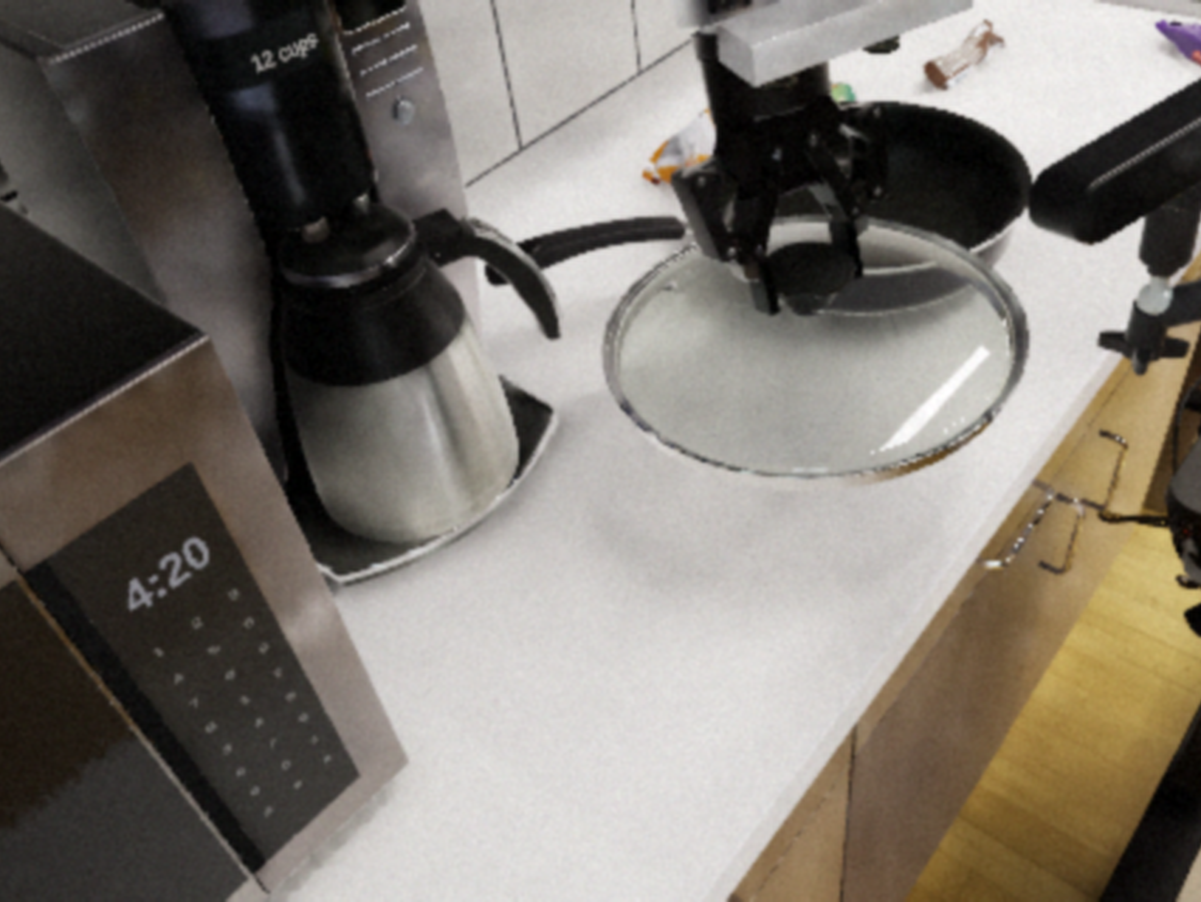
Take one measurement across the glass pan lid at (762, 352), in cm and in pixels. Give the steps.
Real size ~ 27.5 cm
Opposite edges: (601, 352), (1029, 352)
Apparent size = 1029 - 601 = 428 px
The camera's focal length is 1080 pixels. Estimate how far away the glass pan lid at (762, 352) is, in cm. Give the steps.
Distance from the camera = focal length * real size / apparent size = 1080 * 27.5 / 428 = 69.4 cm
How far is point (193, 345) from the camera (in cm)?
39.1
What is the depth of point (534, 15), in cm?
108.5
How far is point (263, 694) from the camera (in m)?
0.491
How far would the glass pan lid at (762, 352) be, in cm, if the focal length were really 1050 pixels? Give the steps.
Distance from the camera = focal length * real size / apparent size = 1050 * 27.5 / 428 = 67.5 cm
